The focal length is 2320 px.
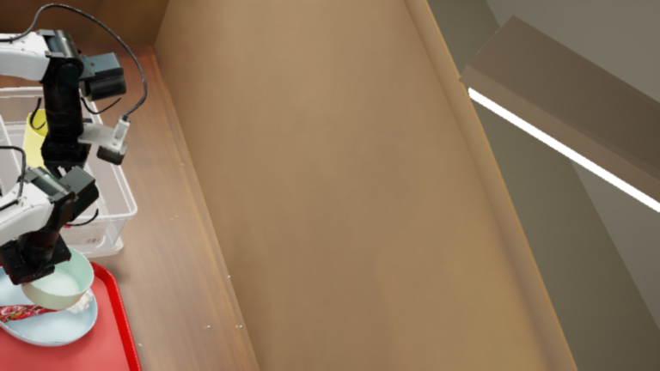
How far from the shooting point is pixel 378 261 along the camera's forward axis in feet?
11.388

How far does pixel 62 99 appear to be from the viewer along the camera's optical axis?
3.668m

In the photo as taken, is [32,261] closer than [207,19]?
Yes

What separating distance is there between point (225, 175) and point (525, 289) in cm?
109.4

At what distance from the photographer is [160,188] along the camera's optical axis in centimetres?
411.4

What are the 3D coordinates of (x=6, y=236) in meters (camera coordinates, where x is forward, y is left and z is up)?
(3.316, 0.462, -0.073)

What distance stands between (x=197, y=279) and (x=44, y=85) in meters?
0.497

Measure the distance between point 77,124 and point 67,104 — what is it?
4.4 centimetres

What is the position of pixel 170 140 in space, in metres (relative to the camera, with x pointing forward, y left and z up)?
(4.218, 0.289, 0.082)

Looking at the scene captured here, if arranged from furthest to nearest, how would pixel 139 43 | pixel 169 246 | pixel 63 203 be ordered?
1. pixel 139 43
2. pixel 169 246
3. pixel 63 203

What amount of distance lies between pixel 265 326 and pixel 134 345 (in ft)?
0.733

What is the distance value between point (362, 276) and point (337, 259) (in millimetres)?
95

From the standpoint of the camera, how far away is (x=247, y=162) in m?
3.957

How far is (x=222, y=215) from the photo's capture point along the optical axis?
405.1 centimetres

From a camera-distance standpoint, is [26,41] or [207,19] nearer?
[26,41]

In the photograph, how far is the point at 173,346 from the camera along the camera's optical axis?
3.843 meters

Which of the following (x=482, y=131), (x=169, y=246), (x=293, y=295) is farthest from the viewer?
(x=169, y=246)

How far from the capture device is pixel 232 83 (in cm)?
403.2

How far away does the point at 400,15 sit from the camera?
3438 millimetres

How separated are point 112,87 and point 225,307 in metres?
0.477

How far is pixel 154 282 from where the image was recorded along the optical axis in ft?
12.916

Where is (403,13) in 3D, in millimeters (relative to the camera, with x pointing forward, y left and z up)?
(3428, -108, 254)

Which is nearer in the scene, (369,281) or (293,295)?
(369,281)
